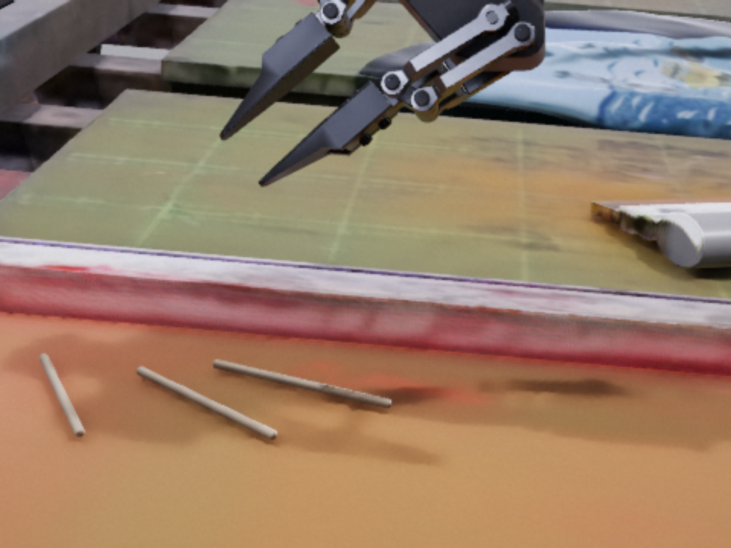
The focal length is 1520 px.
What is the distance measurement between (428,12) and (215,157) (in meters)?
0.42

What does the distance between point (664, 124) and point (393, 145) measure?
10.43 inches

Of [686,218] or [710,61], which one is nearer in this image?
[686,218]

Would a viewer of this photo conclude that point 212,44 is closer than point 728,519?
No

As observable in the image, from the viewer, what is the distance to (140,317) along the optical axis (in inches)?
27.14

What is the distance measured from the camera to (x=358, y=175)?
3.185 ft

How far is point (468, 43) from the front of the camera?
58.2 centimetres

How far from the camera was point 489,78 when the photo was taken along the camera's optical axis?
0.61m

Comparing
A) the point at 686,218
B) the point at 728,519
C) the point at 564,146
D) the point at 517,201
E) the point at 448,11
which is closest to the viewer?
the point at 728,519

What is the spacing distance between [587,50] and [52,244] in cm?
70.7

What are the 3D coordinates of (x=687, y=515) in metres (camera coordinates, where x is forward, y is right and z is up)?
(0.544, 0.115, -0.086)

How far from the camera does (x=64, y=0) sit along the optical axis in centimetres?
125.3

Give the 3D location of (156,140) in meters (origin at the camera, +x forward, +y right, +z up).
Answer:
(1.023, -0.141, 0.089)

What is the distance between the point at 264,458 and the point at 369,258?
253 mm

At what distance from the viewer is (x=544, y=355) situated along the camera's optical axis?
67.9 centimetres

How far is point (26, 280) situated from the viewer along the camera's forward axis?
68.9cm

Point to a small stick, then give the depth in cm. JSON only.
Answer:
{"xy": [221, 410], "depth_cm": 59.6}

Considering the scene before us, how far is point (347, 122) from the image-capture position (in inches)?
23.28
